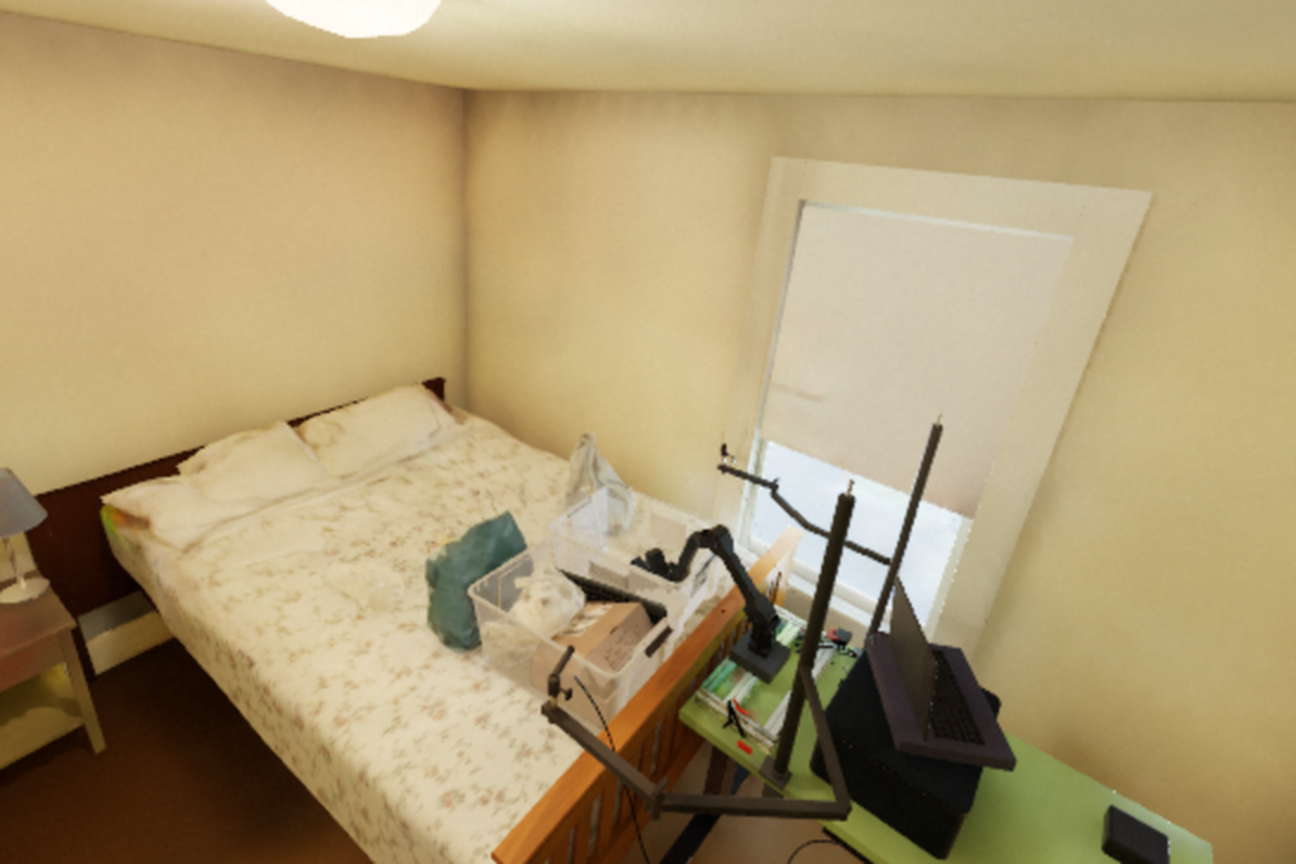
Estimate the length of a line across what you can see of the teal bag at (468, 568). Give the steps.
Real size: about 39.6 cm
Edge pixels: (436, 637), (494, 515)
Size in pixels = sqrt((494 - 436)^2 + (637 - 515)^2) = 135 px
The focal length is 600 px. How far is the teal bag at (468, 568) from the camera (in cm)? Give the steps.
Distance from the camera = focal length * real size / size in pixels = 600 * 39.6 / 135 = 176.0 cm
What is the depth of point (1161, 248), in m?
1.56
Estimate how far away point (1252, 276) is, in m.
1.47
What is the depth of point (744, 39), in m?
1.22
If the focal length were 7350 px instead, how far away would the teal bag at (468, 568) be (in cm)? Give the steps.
Distance from the camera = focal length * real size / size in pixels = 7350 * 39.6 / 135 = 2156.0 cm
